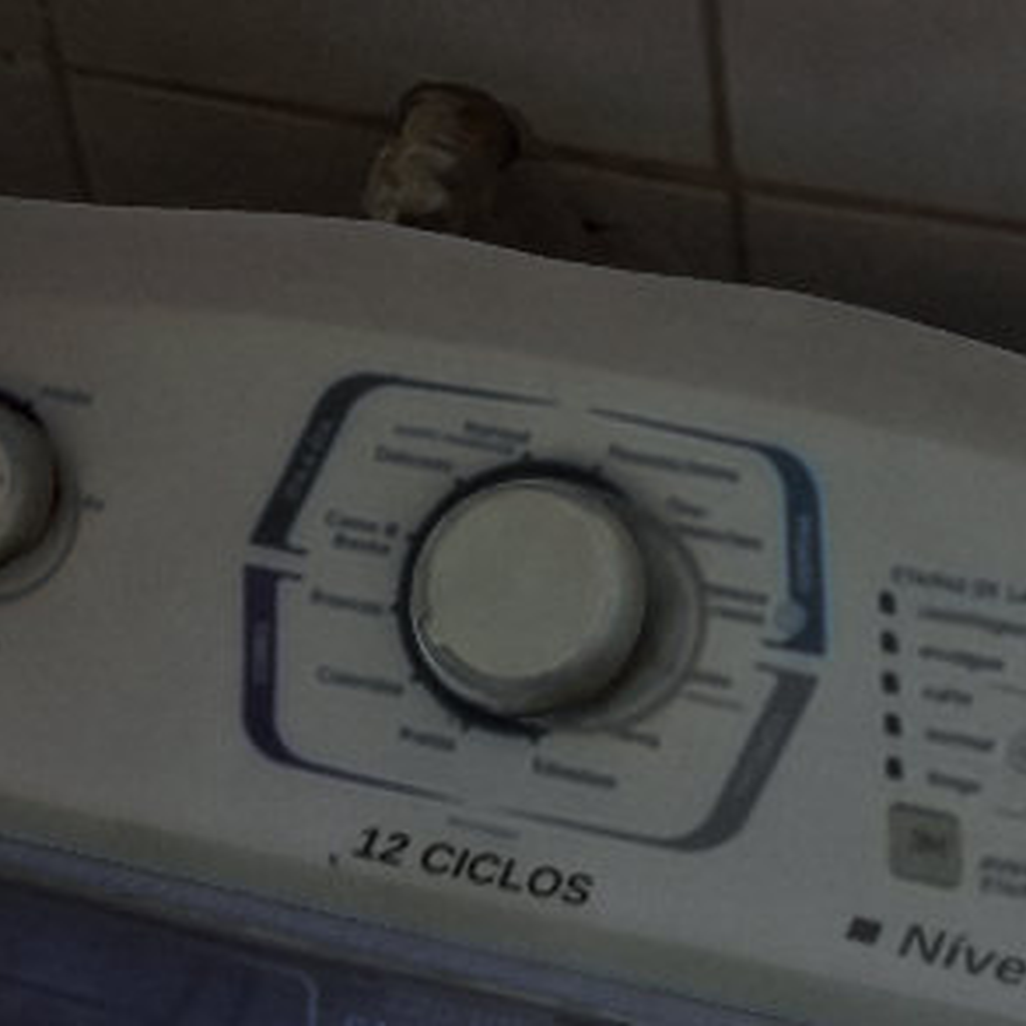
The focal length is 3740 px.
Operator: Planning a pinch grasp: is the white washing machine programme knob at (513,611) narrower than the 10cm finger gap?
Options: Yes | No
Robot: Yes
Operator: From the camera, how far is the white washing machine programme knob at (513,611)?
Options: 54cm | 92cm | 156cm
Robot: 92cm
